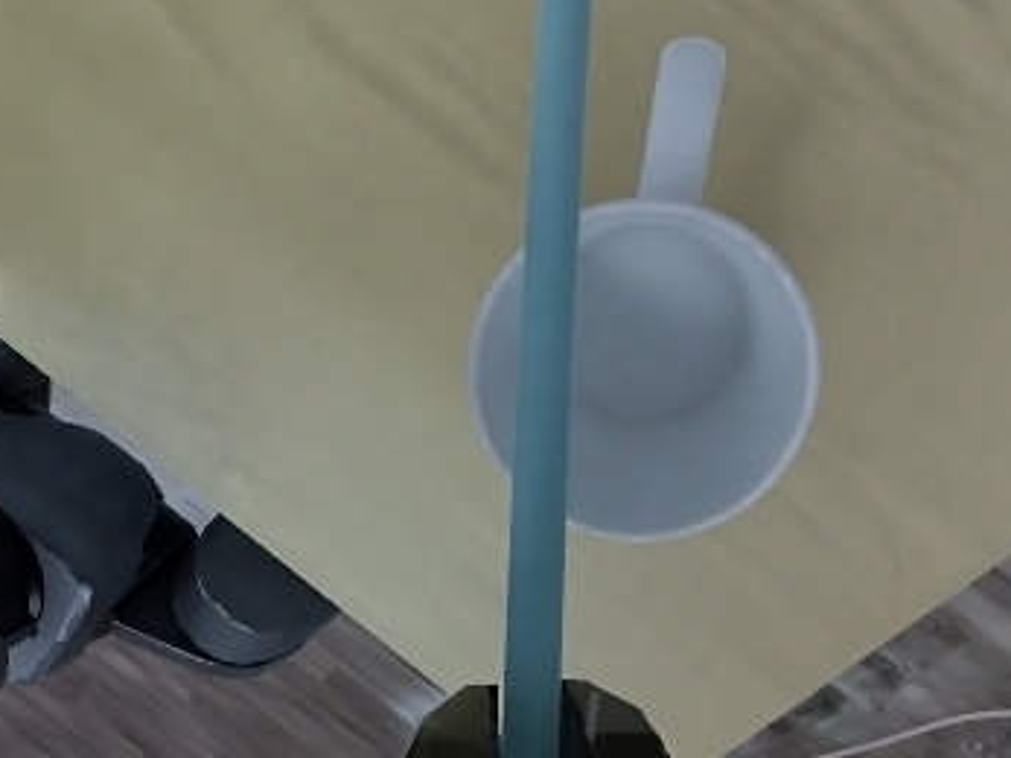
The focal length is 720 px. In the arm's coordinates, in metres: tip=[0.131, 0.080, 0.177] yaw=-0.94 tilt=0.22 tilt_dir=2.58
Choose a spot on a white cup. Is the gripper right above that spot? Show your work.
White cup: at (715, 339)
Going straight down, the gripper lands at: (614, 374)
Offset right in the image ≈ 0.036 m
Offset up in the image ≈ 0.017 m
Image right, in the arm's axes = (cos(yaw), sin(yaw)) = (cos(-0.94), sin(-0.94)) = (0.590, -0.808)
Image up, in the arm's axes = (-sin(yaw), cos(yaw)) = (0.808, 0.590)
Move = offset right · image right + offset up · image up = 0.036 · (0.590, -0.808) + 0.017 · (0.808, 0.590) = (0.035, -0.019) m
Target = tip + move = (0.131, 0.080) + (0.035, -0.019) = (0.166, 0.061) m
Distance to move = √(0.035² + (-0.019)²) = 0.040 m
Lined up (within 0.02 m)? 0.040 ≥ 0.02, so no
